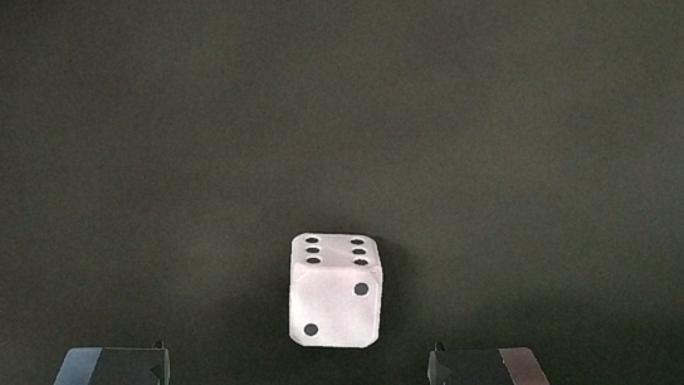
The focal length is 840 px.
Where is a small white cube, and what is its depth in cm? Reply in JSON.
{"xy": [327, 282], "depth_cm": 14.6}
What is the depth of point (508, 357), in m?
0.121
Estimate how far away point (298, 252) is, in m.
0.151
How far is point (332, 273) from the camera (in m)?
0.146
